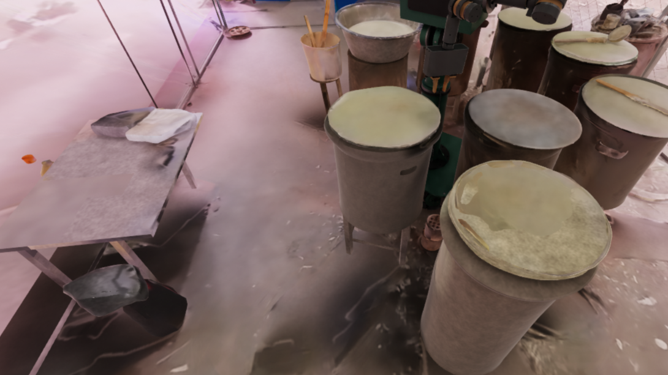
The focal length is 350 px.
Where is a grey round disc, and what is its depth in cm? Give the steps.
Location: (514, 114)
Endpoints: (468, 105), (581, 133)
Span in pixels = sqrt((581 - 468)**2 + (133 - 105)**2) = 116 px
Actual span ~ 39.6 cm
Depth = focal length * actual span / span in pixels = 350 * 39.6 / 116 = 119.5 cm
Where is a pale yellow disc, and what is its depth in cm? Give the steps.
Location: (387, 114)
Endpoints: (327, 117), (440, 117)
Span in pixels = 440 - 327 = 113 px
Actual span ~ 39.9 cm
Depth = focal length * actual span / span in pixels = 350 * 39.9 / 113 = 123.6 cm
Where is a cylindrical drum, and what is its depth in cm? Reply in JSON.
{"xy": [379, 181], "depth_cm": 124.6}
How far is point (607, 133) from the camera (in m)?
1.322
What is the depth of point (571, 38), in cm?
170.1
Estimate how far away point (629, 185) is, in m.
1.463
